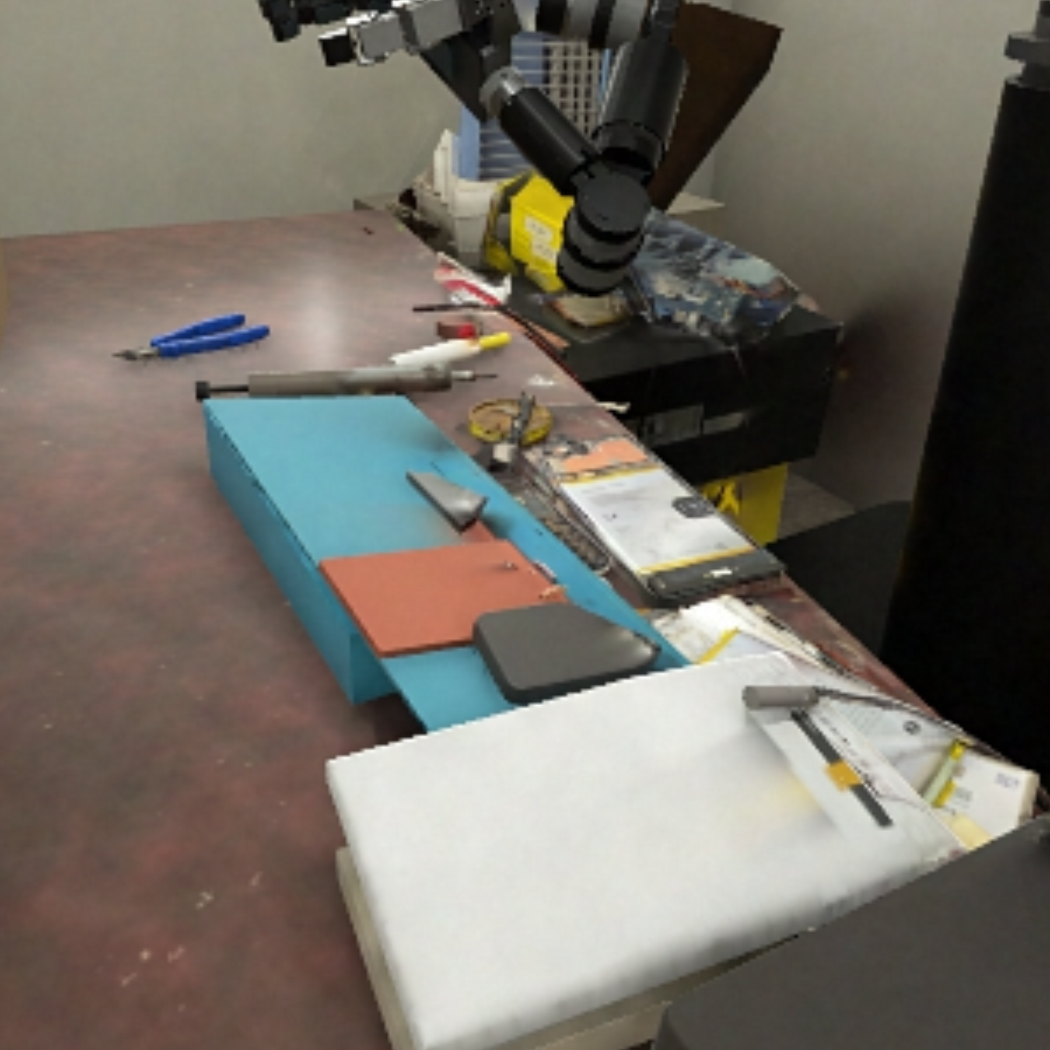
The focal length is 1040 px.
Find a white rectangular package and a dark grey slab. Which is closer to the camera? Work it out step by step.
White rectangular package: at (516, 876), depth ~ 29.0 cm
Dark grey slab: at (547, 645), depth ~ 39.4 cm
Comparison: 29.0 < 39.4
Closer: white rectangular package
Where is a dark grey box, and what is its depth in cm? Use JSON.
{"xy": [1048, 1044], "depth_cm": 23.0}
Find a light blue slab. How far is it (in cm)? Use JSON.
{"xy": [313, 470], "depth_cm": 52.0}
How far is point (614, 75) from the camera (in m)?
0.979
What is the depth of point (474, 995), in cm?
26.1
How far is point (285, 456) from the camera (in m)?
0.530
